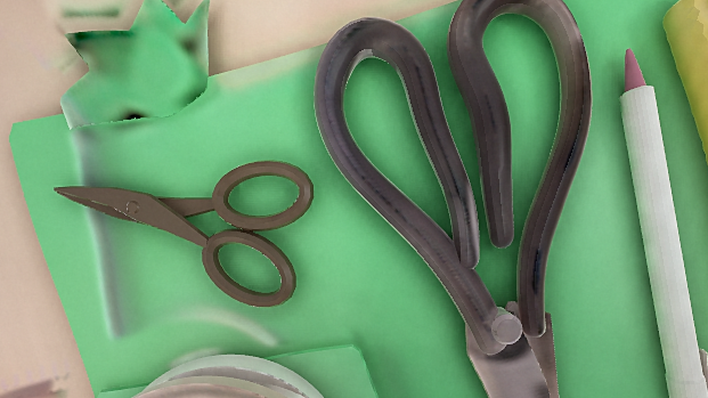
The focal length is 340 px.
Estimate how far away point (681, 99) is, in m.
0.117
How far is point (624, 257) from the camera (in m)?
0.120
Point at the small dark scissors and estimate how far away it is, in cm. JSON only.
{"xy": [146, 208], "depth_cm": 11.2}
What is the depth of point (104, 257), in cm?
11.9
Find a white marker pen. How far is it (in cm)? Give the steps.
Pixel: (668, 250)
Edges: (625, 54), (686, 362)
Size in the image = sqrt((686 - 625)^2 + (362 - 54)^2) = 314 px
Physical size ≈ 10.3 cm
Distance from the camera = focal length * physical size / size in the image = 340 * 10.3 / 314 = 11.2 cm
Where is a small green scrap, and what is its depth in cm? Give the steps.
Pixel: (118, 88)
Edges: (83, 59), (208, 63)
Size in the image = sqrt((208 - 83)^2 + (63 - 59)^2) = 125 px
Physical size ≈ 4.1 cm
Distance from the camera = focal length * physical size / size in the image = 340 * 4.1 / 125 = 11.2 cm
